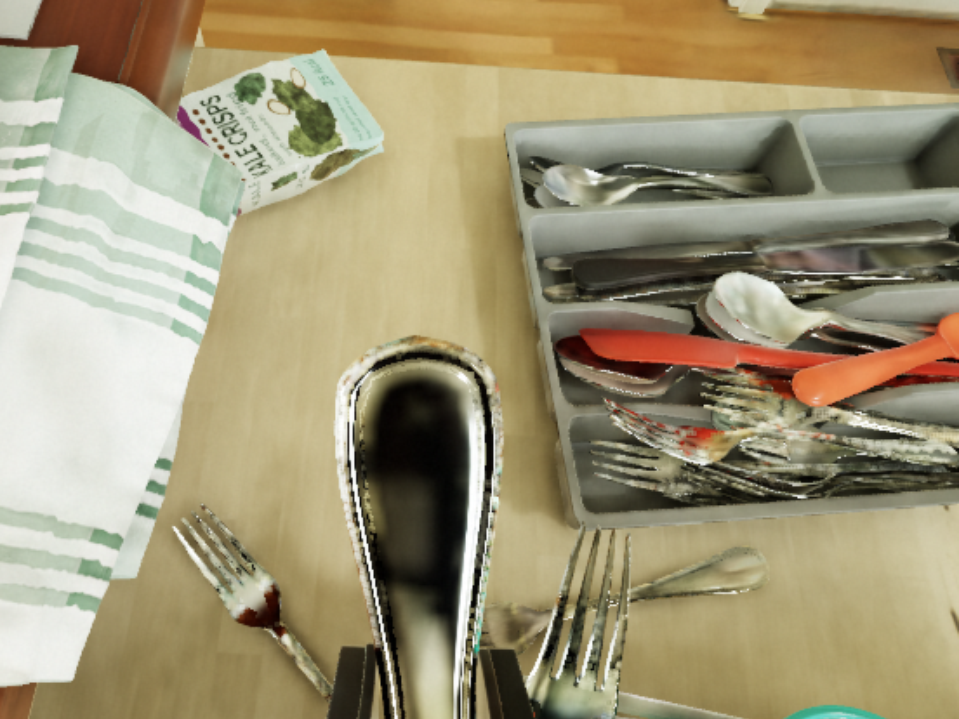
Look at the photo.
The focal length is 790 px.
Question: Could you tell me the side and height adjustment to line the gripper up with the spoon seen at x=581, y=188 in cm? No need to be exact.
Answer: right 11, then up 13

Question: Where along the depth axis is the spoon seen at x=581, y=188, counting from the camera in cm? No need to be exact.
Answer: 50

